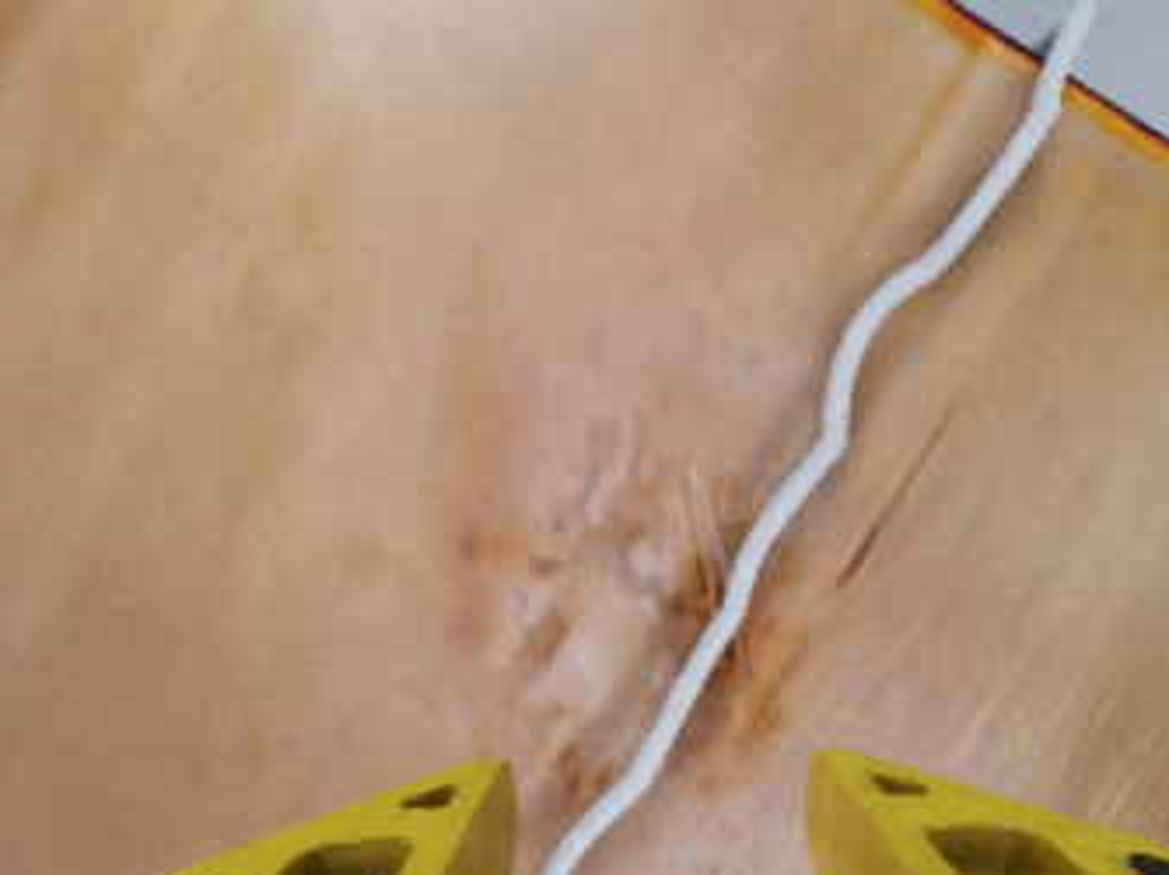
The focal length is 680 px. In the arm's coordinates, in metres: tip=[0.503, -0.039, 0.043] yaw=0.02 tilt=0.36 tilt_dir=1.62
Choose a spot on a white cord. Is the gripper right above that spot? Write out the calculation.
White cord: at (1069, 40)
Spot straight below the gripper: (652, 616)
Gap right in the picture: about 0.116 m
Gap up in the picture: about 0.156 m
Picture right, in the arm's axes = (cos(yaw), sin(yaw)) = (cos(0.02), sin(0.02)) = (1.000, 0.020)
Picture up, in the arm's axes = (-sin(yaw), cos(yaw)) = (-0.020, 1.000)
Move = gap right * picture right + gap up * picture up = 0.116 * (1.000, 0.020) + 0.156 * (-0.020, 1.000) = (0.113, 0.158) m
Goal = tip + move = (0.503, -0.039) + (0.113, 0.158) = (0.616, 0.119) m
Distance to move = sqrt(0.113^2 + 0.158^2) = 0.194 m
Lined up (within 0.02 m)? 0.194 >= 0.02, so no
